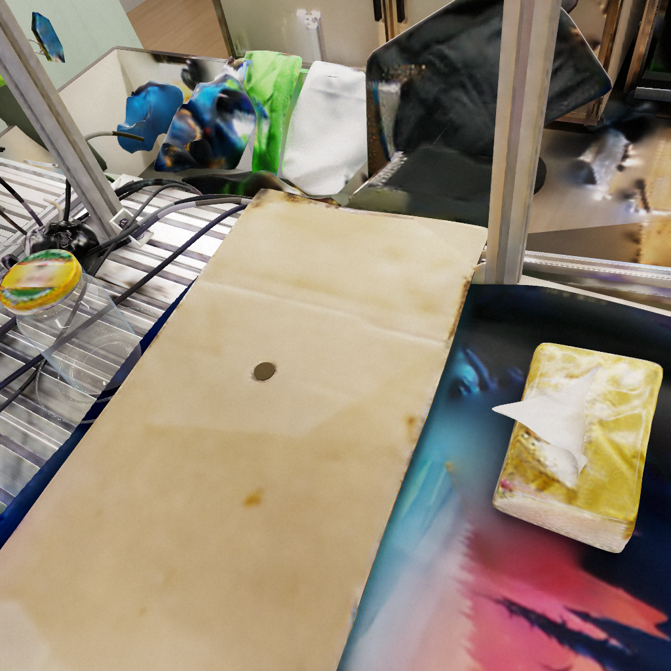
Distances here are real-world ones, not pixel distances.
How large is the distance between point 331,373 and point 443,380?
0.102 meters

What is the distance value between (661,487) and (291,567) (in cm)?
28.0

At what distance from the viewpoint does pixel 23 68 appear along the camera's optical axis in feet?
1.778

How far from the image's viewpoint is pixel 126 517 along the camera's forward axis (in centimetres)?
45.3

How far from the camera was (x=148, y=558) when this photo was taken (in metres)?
0.429

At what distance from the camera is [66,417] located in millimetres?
544

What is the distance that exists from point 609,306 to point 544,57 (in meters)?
0.234

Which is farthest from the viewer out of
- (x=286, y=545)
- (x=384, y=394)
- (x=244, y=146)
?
(x=244, y=146)

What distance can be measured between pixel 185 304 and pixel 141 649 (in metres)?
0.324

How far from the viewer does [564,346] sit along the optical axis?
0.443 m

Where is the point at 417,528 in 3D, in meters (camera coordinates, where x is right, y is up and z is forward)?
(0.062, -0.146, 0.423)

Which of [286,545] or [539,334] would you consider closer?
[286,545]

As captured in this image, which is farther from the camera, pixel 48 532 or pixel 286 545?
pixel 48 532

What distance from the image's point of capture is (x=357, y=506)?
1.407ft

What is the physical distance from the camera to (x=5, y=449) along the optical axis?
1.746 ft

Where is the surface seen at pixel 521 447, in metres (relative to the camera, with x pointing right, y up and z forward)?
(0.133, -0.080, 0.398)

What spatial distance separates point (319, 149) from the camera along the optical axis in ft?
4.252
